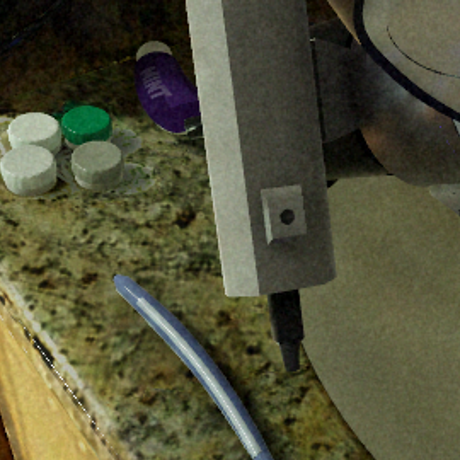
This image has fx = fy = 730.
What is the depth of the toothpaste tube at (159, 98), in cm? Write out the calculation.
True size ≈ 3.8 cm
Edge pixels: (144, 109), (188, 78)
Apparent size = √((188 − 144)² + (109 − 78)²) = 54 px
Depth = focal length × true size ÷ apparent size = 730 × 3.8 ÷ 54 = 51.4 cm
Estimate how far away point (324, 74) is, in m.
0.279
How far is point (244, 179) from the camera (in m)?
0.259
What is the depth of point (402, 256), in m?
0.621
